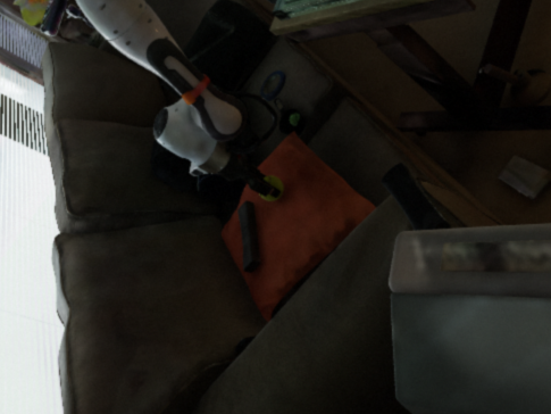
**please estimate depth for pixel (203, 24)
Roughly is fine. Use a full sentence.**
Relative to the camera, pixel (203, 24) sits at a depth of 2.3 metres.

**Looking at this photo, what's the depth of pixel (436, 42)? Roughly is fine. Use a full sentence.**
From the viewpoint of this photo, pixel (436, 42) is 2.2 metres away.

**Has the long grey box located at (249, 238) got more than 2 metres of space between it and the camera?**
Nope

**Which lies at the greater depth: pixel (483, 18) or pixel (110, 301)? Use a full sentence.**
Comparing how far pixel (483, 18) and pixel (110, 301) are from the camera, the farther is pixel (483, 18).

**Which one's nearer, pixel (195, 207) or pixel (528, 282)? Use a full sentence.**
Between pixel (195, 207) and pixel (528, 282), the lens is nearest to pixel (528, 282).

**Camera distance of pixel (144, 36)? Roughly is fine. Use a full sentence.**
From where the picture was taken, pixel (144, 36) is about 1.2 metres away.

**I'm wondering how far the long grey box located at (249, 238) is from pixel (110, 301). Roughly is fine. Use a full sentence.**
The estimated distance from the long grey box located at (249, 238) to pixel (110, 301) is 0.4 metres.

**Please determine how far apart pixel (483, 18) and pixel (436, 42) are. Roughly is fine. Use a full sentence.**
The distance of pixel (483, 18) from pixel (436, 42) is about 0.2 metres.

